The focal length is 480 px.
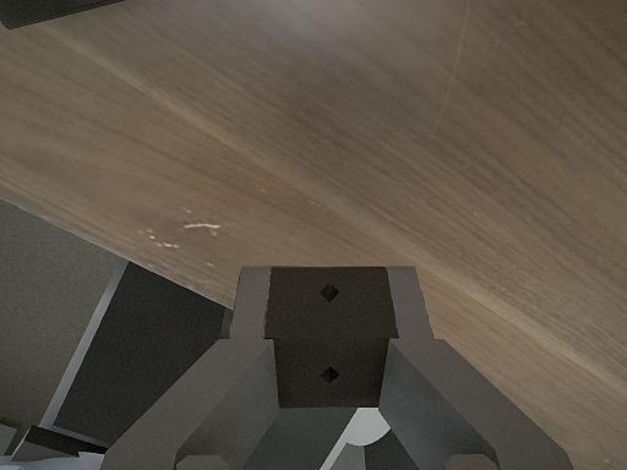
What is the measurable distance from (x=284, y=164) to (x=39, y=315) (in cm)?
168.1

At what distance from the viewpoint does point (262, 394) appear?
0.225ft

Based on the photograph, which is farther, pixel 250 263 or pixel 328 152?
pixel 250 263

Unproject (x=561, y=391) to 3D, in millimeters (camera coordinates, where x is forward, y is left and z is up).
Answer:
(386, -201, -127)

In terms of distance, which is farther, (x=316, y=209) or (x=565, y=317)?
(x=565, y=317)

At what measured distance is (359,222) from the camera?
0.921ft

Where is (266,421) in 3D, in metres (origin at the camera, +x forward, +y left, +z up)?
(0.073, 0.007, -0.029)

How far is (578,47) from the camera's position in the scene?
0.22 metres

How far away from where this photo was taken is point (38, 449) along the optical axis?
16.74 inches

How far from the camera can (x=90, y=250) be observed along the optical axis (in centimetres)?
144.4

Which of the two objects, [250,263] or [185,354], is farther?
[185,354]

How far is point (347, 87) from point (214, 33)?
6.6 cm

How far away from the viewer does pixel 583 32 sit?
21.4cm

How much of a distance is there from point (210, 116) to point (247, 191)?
4.7cm

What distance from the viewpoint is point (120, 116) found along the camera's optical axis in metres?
0.24

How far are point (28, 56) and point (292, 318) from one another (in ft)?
0.73

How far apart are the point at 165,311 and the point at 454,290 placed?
1.280ft

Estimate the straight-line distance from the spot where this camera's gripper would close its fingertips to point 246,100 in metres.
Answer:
0.17

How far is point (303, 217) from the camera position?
279 millimetres

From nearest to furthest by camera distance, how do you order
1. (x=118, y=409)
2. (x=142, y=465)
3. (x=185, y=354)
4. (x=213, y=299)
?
(x=142, y=465) → (x=213, y=299) → (x=118, y=409) → (x=185, y=354)

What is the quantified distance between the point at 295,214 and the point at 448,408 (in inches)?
8.82

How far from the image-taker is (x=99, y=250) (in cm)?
144.4

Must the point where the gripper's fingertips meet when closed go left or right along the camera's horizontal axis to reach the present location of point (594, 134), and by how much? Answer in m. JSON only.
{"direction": "right", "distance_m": 0.142}

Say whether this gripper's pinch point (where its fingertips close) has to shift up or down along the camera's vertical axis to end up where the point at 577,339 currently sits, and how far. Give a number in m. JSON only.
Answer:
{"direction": "down", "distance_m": 0.067}

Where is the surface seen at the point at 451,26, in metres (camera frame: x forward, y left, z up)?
(0.212, -0.062, 0.093)

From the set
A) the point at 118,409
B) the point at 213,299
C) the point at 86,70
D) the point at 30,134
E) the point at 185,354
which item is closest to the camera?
the point at 86,70

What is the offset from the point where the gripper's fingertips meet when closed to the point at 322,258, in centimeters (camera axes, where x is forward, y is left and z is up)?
(21.2, -0.3, -0.6)
